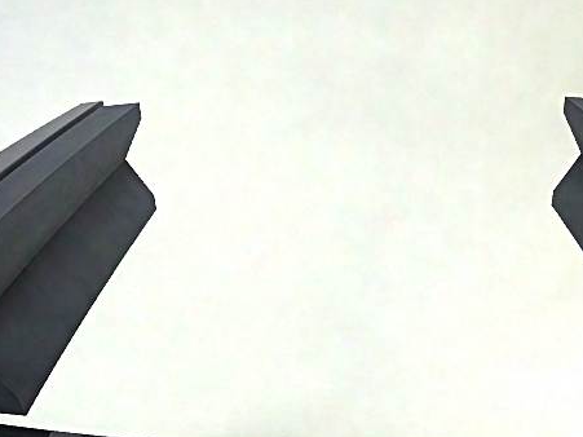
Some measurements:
If you stretched a string from the surface at (x=31, y=243) straight to the surface at (x=71, y=136), how long would it be? (in cm) Spell it out.
Answer:
two centimetres
How far is the surface at (x=22, y=219) located from the surface at (x=107, y=207)? (in cm) Spell it out.
Answer:
three centimetres
Measure how far the surface at (x=7, y=208) and the surface at (x=63, y=263) are from each other. (in cm) Spell it out.
Answer:
two centimetres
What depth does the camera see the surface at (x=107, y=207) at? (in cm) Spell it out.
Answer:
nine centimetres
Please report the distance between the lens and the surface at (x=7, y=208). (in cm) Spell it out.
Answer:
six centimetres
Is the distance from the camera to the surface at (x=22, y=219) greater than the distance to the surface at (x=71, y=136)? Yes or no?
Answer:
no
